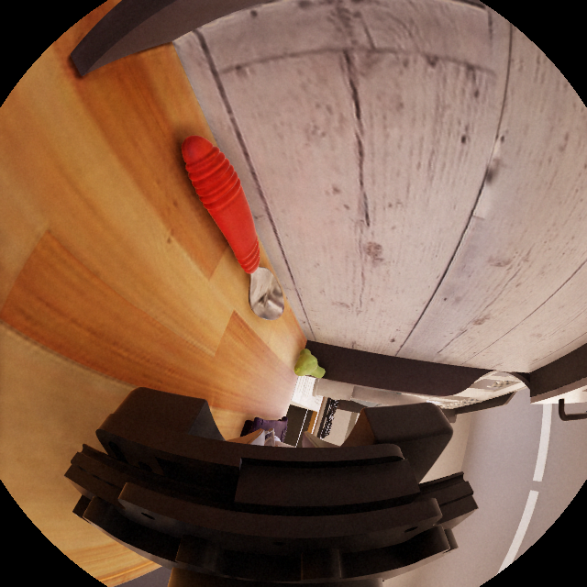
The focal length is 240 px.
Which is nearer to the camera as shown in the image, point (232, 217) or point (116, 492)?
point (116, 492)

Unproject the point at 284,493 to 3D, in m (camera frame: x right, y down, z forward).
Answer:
(-0.001, 0.030, 0.027)

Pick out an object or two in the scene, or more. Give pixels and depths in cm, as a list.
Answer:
- green toy vegetable (308, 366): 26.3 cm
- utensil (218, 172): 8.2 cm

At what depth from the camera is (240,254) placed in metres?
0.119

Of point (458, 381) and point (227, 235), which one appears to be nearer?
point (227, 235)

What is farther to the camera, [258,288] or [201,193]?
[258,288]

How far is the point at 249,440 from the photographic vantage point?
9.3 cm

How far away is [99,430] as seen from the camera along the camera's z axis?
3.0 centimetres

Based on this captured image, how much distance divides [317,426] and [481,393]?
1.486ft

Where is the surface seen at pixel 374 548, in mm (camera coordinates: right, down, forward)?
(15, 46, 24)

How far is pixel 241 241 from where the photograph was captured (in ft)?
0.368

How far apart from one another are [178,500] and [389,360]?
29.9 cm

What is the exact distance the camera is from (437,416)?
41 millimetres

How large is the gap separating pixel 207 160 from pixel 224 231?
0.035 meters

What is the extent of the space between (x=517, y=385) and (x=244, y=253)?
0.633 metres

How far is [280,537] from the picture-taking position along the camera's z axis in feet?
0.063

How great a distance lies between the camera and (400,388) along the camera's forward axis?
25.9 centimetres

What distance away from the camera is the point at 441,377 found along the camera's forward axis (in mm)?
252
